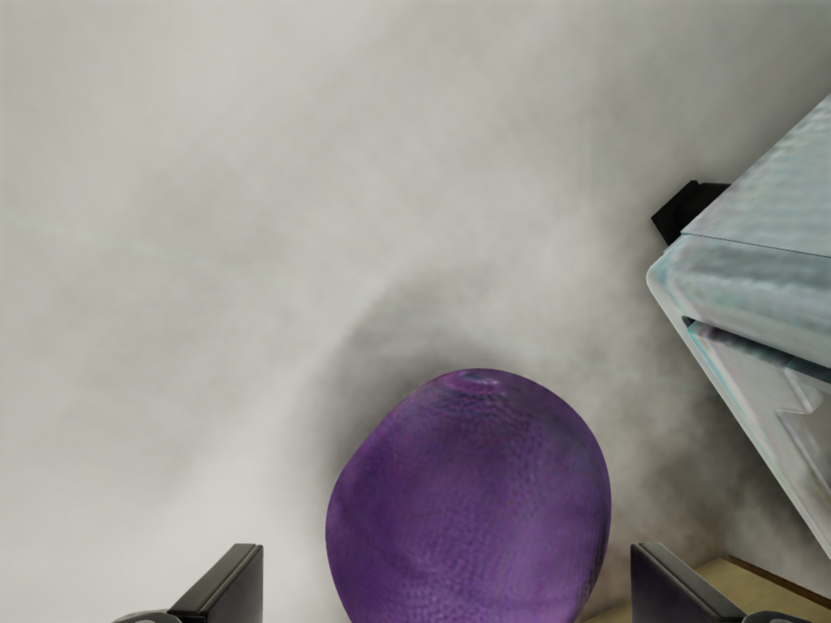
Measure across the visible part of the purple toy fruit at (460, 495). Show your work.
Real span ~ 7.1 cm
Endpoints: (331, 495), (611, 495)
Span in the image = 611 - 331 = 280 px
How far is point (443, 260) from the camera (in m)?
0.168
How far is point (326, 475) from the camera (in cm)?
17.6
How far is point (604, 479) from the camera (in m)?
0.142
